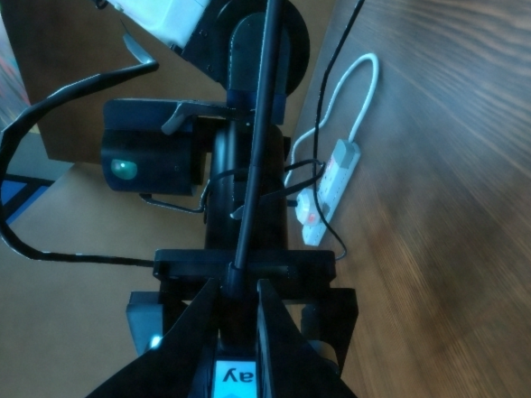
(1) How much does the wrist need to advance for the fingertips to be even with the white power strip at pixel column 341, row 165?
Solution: Approx. 34.8 centimetres.
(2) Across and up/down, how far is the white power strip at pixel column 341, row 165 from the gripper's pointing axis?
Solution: It's 14.8 centimetres right and 7.4 centimetres down.
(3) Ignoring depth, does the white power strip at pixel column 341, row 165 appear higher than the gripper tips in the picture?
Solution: Yes.
